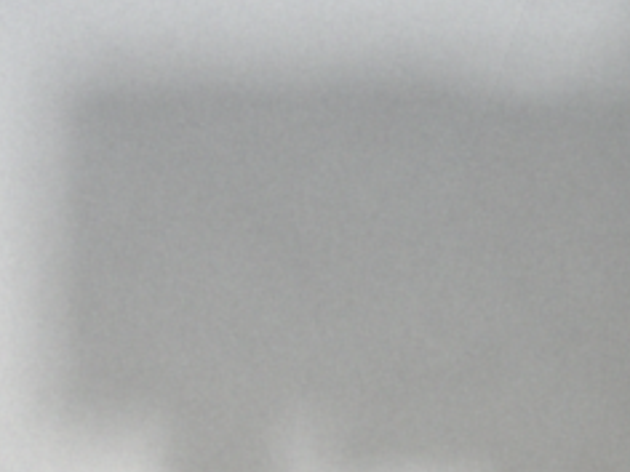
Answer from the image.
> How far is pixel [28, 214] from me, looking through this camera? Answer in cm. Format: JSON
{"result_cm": 32.0}
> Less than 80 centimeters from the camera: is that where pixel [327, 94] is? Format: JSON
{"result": true}
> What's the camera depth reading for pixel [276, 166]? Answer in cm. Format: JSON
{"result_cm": 33.3}
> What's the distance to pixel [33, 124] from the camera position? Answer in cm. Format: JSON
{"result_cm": 31.8}
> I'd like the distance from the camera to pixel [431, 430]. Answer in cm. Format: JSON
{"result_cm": 34.8}
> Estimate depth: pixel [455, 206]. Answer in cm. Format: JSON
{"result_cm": 34.4}
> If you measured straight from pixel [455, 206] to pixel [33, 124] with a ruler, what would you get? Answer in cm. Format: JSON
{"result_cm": 8.7}
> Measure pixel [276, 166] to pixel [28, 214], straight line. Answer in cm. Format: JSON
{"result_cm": 4.9}
